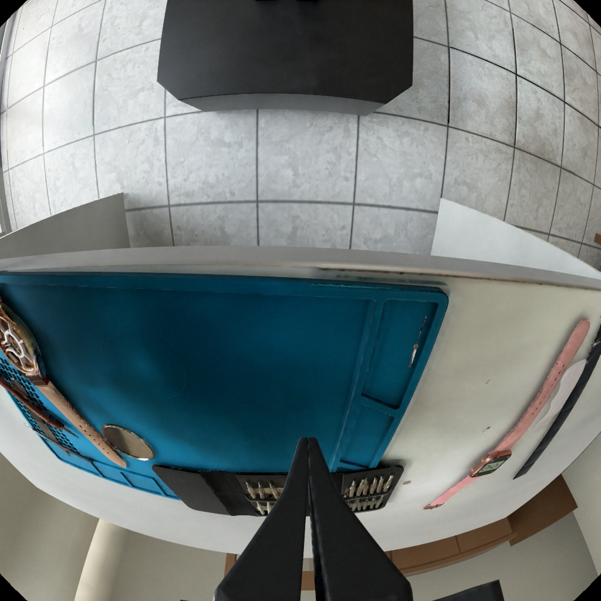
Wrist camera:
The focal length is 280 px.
Prompt: Report the point-to-point distance between the white plastic spacer ring at pixel (20, 341) and the pink watch strap at pixel (573, 347). Use m.
Response: About 0.372 m.

Prompt: how much deeper in the frame is the dark strap at pixel (592, 358) than the white plastic spacer ring at pixel (20, 341)
Use m.
Response: About 0.021 m.

Prompt: what is distance of the pink digital watch at pixel (494, 458) to the camera
Use m.
Response: About 0.179 m.

Prompt: How far away does the pink watch strap at pixel (573, 347) sit from the point where this was shot, in m?
Response: About 0.127 m.

Prompt: How far away from the viewer does the rose gold watch at pixel (51, 392) sit, in m?
Response: About 0.138 m.

Prompt: Checking: how far is pixel (284, 459) from my camera right now, in m?
Response: About 0.169 m.

Prompt: How far does the camera sit from pixel (482, 530), in m?
Response: About 0.974 m.

Prompt: Could you estimate how far pixel (331, 57) is from the camera, in m?
Response: About 0.455 m.

